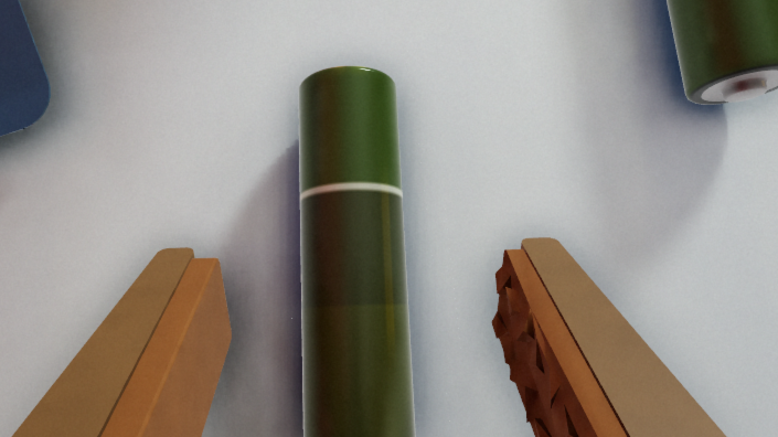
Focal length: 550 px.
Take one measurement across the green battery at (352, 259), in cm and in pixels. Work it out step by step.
True span ≈ 1.4 cm
Opposite edges: (301, 261), (405, 258)
Span in the image = √((405 - 301)² + (261 - 258)²) = 104 px
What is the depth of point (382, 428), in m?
0.064
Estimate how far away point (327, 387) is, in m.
0.065
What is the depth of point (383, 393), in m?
0.065
